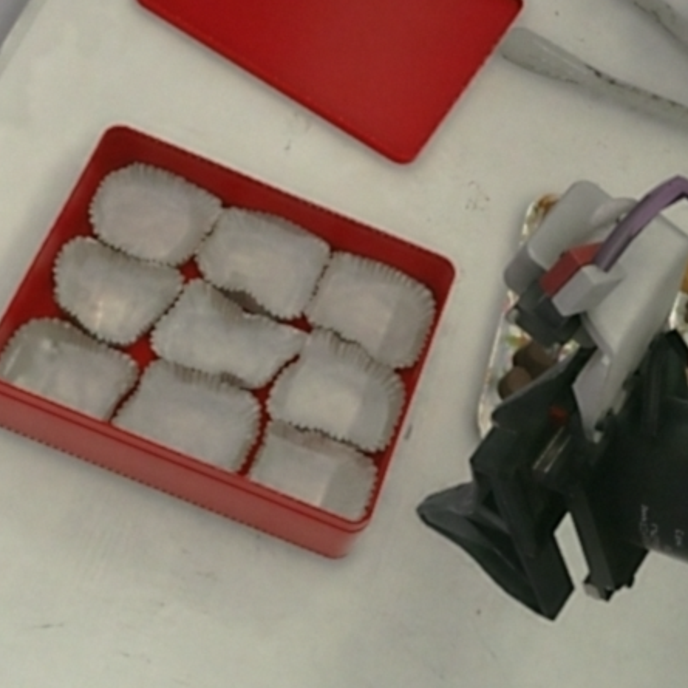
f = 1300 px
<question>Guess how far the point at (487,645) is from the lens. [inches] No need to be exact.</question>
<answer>About 32 inches.</answer>
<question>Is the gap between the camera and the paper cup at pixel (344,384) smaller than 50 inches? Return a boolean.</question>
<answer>True</answer>
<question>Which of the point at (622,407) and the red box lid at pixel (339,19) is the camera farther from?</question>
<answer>The red box lid at pixel (339,19).</answer>
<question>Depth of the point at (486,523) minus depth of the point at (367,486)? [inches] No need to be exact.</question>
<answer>About -11 inches.</answer>
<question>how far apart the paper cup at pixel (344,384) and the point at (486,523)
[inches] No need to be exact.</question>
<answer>About 13 inches.</answer>
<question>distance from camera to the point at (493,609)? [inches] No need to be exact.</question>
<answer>About 32 inches.</answer>
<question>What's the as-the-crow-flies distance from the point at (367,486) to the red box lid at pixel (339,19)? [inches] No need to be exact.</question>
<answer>About 15 inches.</answer>
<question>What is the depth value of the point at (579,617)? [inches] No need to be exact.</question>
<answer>About 33 inches.</answer>
